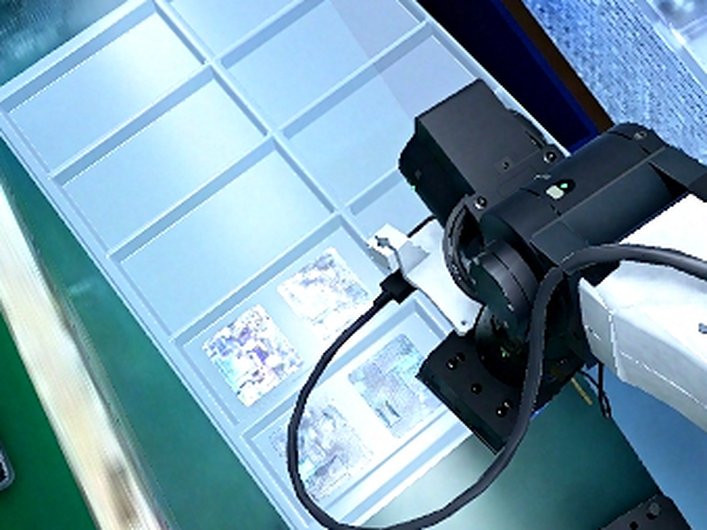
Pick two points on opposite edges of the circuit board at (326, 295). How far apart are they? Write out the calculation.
Actual size ≈ 5.7 cm
Edge pixels: (300, 317), (354, 274)
Apparent size = √((354 - 300)² + (317 - 274)²) = 69 px
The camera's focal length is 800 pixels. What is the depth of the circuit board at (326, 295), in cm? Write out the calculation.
Depth = focal length · actual size / apparent size = 800 · 5.7 / 69 = 66.1 cm
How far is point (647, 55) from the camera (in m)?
1.078
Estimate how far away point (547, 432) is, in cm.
62.3
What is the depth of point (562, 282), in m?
0.279
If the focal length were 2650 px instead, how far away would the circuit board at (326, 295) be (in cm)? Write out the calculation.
Depth = focal length · actual size / apparent size = 2650 · 5.7 / 69 = 218.9 cm
